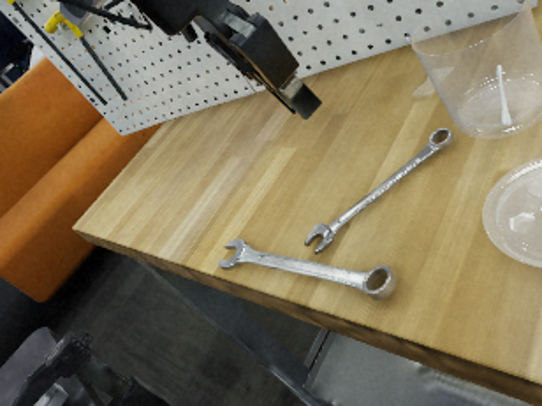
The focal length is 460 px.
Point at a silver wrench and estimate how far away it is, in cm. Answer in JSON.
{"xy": [382, 188], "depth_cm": 40.9}
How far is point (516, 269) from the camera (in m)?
0.292
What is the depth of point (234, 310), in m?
0.869
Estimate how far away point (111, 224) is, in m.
0.712
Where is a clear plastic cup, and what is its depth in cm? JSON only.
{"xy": [477, 46], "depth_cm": 32.4}
